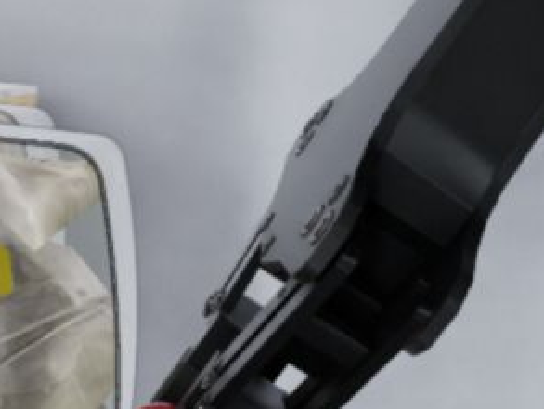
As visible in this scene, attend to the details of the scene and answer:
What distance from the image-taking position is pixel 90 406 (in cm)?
25.2

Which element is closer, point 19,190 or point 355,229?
point 355,229

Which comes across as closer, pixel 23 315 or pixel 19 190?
pixel 19 190

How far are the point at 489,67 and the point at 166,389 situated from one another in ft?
0.320

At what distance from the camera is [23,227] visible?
0.228 metres

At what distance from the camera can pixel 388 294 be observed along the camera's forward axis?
0.693 ft

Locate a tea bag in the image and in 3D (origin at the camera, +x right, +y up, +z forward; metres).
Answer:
[39,203], at (-0.045, 0.000, 0.231)

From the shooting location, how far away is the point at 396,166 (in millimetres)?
204

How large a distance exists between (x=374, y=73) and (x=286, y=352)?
58 mm

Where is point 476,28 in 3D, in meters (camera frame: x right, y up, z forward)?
(0.034, 0.029, 0.204)

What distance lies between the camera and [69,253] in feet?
0.860

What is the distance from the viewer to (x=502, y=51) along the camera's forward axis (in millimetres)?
205

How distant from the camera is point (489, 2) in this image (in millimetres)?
203

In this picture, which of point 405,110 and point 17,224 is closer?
point 405,110

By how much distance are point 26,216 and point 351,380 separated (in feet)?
0.232

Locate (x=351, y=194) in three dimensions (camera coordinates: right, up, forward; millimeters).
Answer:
(13, 2, 191)

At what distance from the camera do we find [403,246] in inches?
8.37
